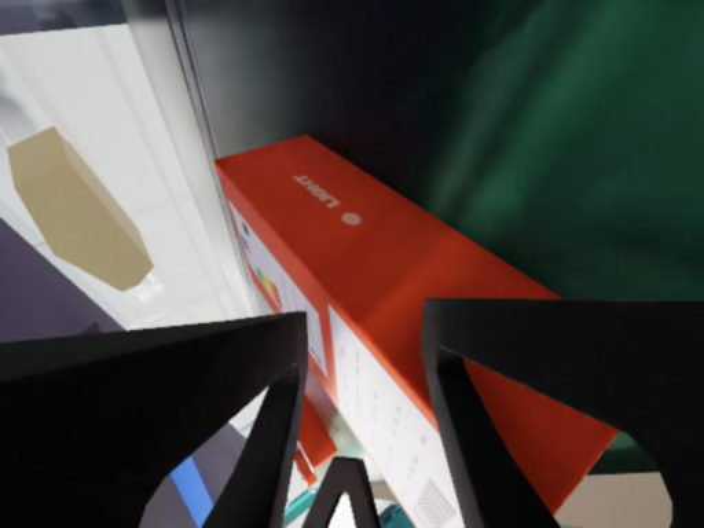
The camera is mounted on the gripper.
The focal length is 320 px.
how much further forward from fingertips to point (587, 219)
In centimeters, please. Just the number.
0.9
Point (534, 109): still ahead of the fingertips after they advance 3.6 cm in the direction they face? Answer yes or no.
No
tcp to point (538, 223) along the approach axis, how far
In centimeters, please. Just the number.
2.0
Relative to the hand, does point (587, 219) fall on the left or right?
right
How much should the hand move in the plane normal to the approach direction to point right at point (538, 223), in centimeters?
5.2 right, 2.4 up
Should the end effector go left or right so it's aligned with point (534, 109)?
right
